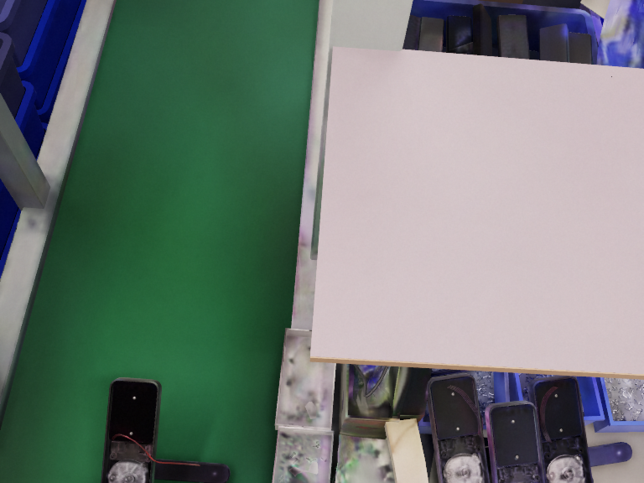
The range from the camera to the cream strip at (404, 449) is 90.1 cm.
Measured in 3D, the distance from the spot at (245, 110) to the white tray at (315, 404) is 53.0 cm.
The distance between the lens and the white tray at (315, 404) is 98.6 cm.
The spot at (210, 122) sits 122.6 cm from the camera.
